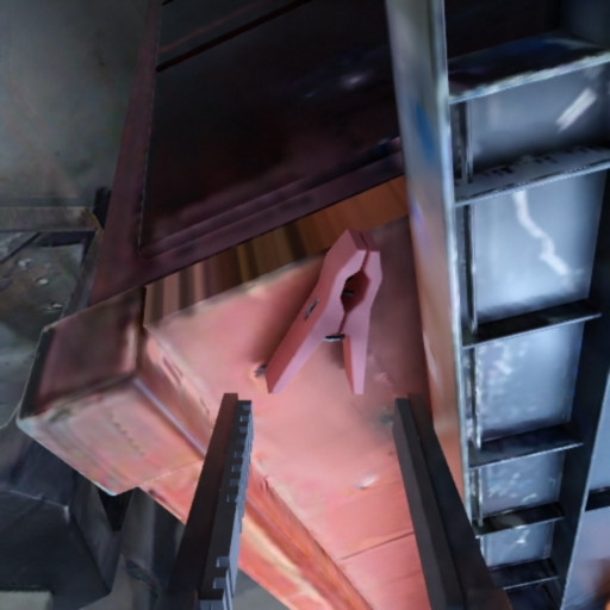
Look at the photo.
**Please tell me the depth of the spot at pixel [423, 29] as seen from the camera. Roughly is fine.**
8cm.

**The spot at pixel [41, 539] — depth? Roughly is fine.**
50cm.

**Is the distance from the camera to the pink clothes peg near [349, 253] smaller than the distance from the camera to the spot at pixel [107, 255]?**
Yes.

